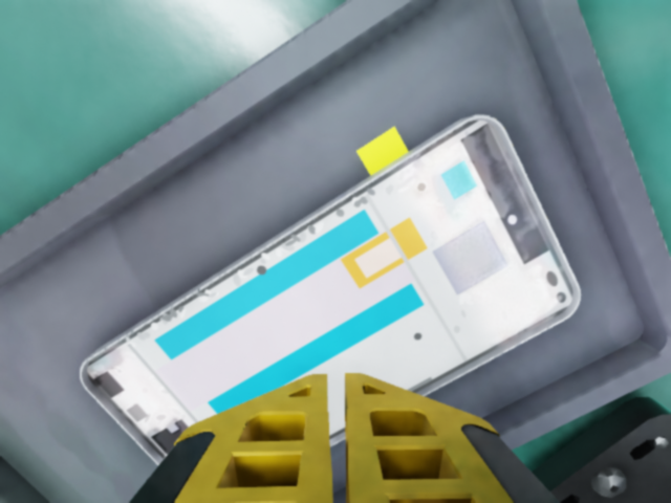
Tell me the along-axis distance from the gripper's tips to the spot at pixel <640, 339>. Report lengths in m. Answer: 0.036
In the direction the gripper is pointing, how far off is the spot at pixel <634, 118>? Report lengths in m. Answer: 0.055
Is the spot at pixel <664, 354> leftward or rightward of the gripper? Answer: right
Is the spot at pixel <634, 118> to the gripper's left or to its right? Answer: right
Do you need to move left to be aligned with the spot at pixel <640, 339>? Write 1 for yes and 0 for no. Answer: 0
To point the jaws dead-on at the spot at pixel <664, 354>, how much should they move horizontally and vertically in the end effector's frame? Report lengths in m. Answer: 0.115 to the right; 0.014 down
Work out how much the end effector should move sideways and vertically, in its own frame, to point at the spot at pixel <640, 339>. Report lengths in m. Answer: 0.113 to the right; 0.014 down
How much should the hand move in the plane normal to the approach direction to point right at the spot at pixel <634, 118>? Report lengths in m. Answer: 0.100 to the right; 0.061 up
